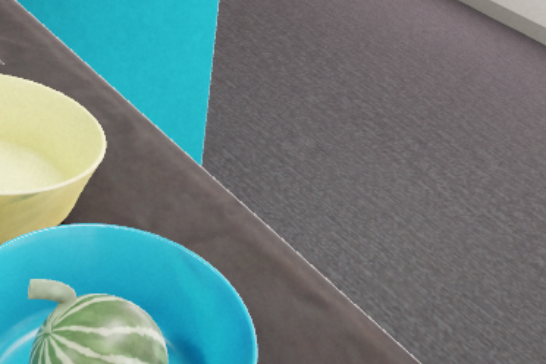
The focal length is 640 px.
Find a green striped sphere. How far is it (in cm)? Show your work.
Position in the image: (119, 355)
Opposite edges: (29, 354), (166, 354)
Span in pixels = 166 - 29 = 137 px
Actual span ≈ 5.0 cm
Depth = focal length × actual span / span in pixels = 640 × 5.0 / 137 = 23.4 cm
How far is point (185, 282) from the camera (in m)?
0.296
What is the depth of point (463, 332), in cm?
131.6
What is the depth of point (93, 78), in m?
0.517
